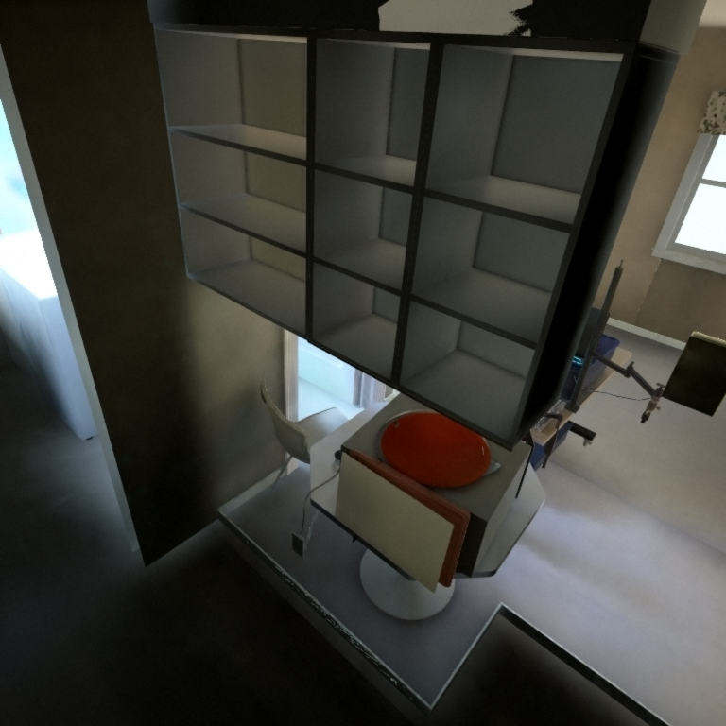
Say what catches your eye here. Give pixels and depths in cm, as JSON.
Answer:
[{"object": "rectangular panel", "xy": [426, 532], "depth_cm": 150.3}, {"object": "red round mat", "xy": [450, 453], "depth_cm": 167.3}]

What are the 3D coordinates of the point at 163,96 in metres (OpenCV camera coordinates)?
(-0.648, -0.862, 1.561)

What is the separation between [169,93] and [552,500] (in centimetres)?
280.6

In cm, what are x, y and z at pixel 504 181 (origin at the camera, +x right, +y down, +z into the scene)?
(35.0, -45.1, 119.3)

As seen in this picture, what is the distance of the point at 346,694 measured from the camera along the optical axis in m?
1.95

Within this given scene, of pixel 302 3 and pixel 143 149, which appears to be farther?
pixel 143 149

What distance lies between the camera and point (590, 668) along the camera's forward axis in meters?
2.02

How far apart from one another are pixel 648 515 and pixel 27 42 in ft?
11.47

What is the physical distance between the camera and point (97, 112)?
144.2cm

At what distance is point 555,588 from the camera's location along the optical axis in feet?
7.92

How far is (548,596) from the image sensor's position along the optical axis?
237.7 centimetres

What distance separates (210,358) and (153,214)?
68.0cm

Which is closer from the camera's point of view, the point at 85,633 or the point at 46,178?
the point at 46,178

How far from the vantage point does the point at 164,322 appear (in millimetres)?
1899

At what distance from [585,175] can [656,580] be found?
2.32 metres

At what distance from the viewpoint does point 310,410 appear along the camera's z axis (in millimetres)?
3490

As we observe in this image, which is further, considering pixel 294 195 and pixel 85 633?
pixel 85 633

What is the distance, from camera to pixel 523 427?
45.37 inches
